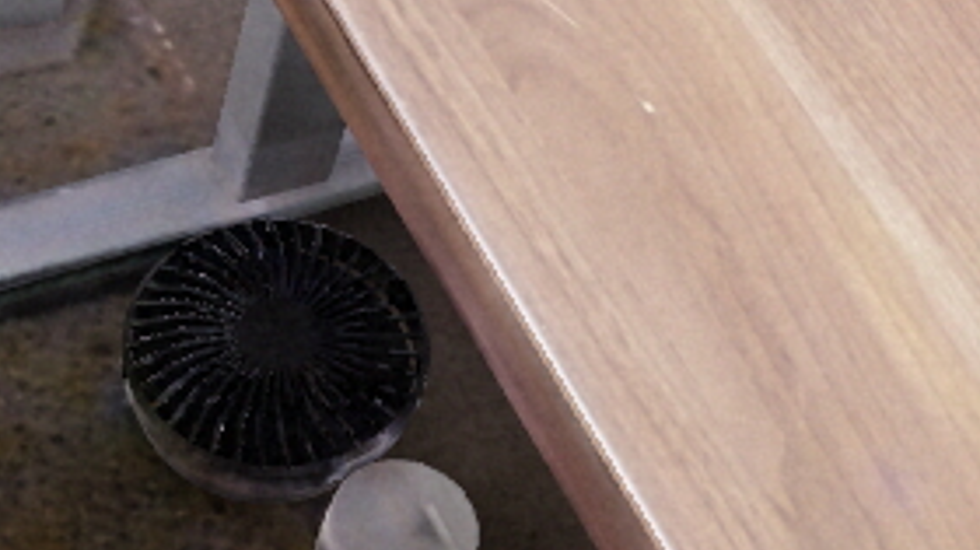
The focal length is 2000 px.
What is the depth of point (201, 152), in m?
1.512
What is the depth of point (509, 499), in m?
1.463
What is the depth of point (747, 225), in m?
0.502
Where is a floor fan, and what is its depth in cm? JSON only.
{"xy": [257, 320], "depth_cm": 137.3}
